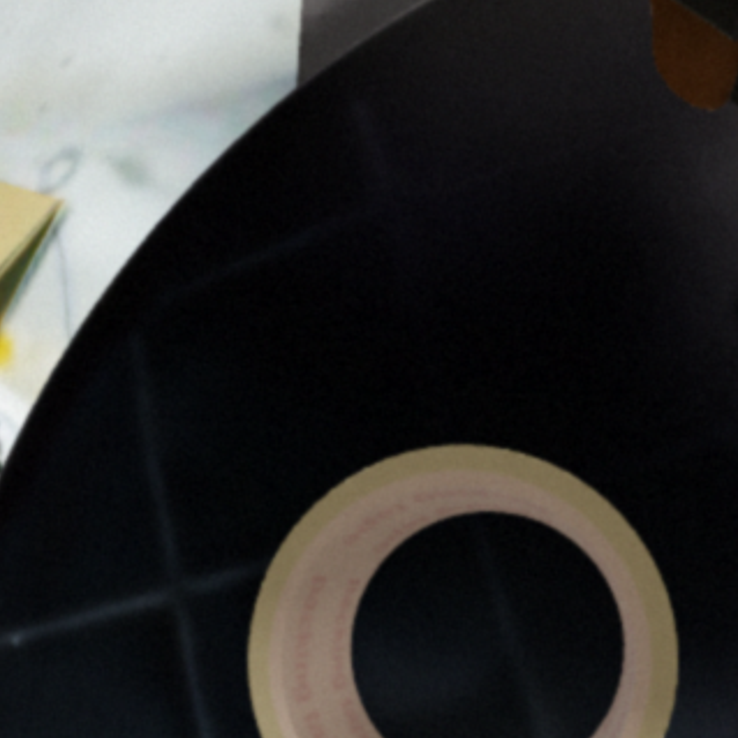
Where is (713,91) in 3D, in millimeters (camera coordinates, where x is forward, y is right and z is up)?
(106, 57, 48)

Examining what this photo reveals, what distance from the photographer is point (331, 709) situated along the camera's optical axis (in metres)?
0.17

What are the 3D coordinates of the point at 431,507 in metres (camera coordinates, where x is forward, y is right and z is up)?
(0.175, 0.016, -0.034)

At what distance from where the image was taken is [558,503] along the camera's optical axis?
14.1 centimetres

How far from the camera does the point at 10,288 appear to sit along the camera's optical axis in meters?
1.20

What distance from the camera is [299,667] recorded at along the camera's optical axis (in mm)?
157

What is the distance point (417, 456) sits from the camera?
0.503 ft

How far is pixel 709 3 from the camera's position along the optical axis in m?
0.08

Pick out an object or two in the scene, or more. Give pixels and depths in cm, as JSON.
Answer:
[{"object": "yellowish tape roll", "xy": [355, 519], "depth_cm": 15.4}]

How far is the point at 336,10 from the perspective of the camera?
2.160 feet

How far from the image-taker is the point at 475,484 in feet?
0.48
